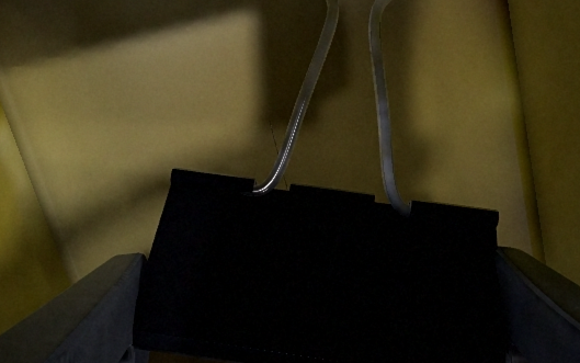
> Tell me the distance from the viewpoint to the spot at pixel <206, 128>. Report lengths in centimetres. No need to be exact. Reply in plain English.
The z-distance from the camera to the spot at pixel <206, 128> is 16 cm.
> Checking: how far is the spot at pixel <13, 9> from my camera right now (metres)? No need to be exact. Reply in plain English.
Relative to the camera, the spot at pixel <13, 9> sits at a depth of 0.15 m.
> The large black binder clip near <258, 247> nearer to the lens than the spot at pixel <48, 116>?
Yes.
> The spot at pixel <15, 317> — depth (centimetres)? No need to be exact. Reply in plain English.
The spot at pixel <15, 317> sits 14 cm from the camera.
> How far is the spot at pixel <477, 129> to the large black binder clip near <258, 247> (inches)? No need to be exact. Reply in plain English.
The segment joining the spot at pixel <477, 129> and the large black binder clip near <258, 247> has a length of 3 in.
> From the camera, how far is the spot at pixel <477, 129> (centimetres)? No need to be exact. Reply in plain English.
In camera coordinates, the spot at pixel <477, 129> has a depth of 16 cm.
